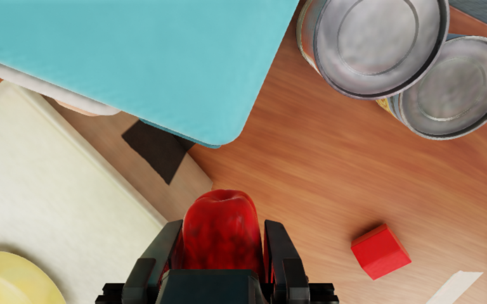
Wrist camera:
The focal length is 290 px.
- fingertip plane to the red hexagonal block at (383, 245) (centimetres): 9.1
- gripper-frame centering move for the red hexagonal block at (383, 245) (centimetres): right by 14.4, down by 7.3
